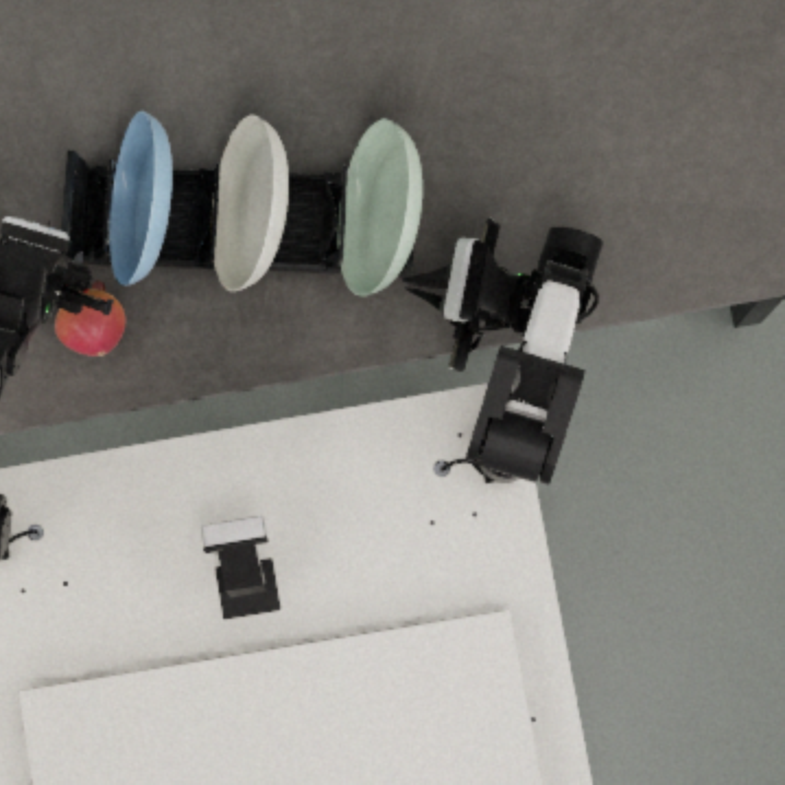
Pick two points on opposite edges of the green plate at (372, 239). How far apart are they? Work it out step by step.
Physical span ≈ 19.9 cm
Edge pixels: (378, 292), (388, 120)
Apparent span = √((388 - 378)² + (292 - 120)²) = 172 px
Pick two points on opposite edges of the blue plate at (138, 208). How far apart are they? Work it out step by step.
Physical span ≈ 18.8 cm
Edge pixels: (131, 283), (150, 114)
Apparent span = √((150 - 131)² + (283 - 114)²) = 170 px
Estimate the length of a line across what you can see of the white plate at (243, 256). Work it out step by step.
Physical span ≈ 19.7 cm
Edge pixels: (247, 285), (257, 116)
Apparent span = √((257 - 247)² + (285 - 116)²) = 169 px
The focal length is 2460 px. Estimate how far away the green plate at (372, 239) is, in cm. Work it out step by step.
Distance = focal length × physical span / apparent span = 2460 × 19.9 / 172 = 284.6 cm
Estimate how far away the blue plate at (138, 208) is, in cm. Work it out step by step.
Distance = focal length × physical span / apparent span = 2460 × 18.8 / 170 = 272.0 cm
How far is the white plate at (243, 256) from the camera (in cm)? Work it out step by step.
Distance = focal length × physical span / apparent span = 2460 × 19.7 / 169 = 286.8 cm
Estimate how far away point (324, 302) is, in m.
2.819
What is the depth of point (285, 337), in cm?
281.9
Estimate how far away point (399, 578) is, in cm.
276.9
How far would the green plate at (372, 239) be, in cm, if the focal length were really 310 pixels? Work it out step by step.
Distance = focal length × physical span / apparent span = 310 × 19.9 / 172 = 35.9 cm
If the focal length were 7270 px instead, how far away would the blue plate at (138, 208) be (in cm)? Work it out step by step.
Distance = focal length × physical span / apparent span = 7270 × 18.8 / 170 = 804.0 cm
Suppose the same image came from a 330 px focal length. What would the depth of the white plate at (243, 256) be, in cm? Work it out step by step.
Distance = focal length × physical span / apparent span = 330 × 19.7 / 169 = 38.5 cm
